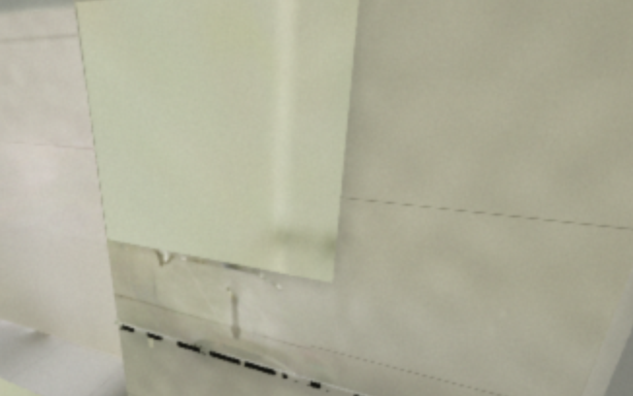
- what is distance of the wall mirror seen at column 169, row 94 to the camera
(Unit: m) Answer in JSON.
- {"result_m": 1.41}
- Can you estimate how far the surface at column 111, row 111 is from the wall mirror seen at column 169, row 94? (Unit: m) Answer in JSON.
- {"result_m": 0.29}
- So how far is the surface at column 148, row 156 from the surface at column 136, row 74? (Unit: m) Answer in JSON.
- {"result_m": 0.30}
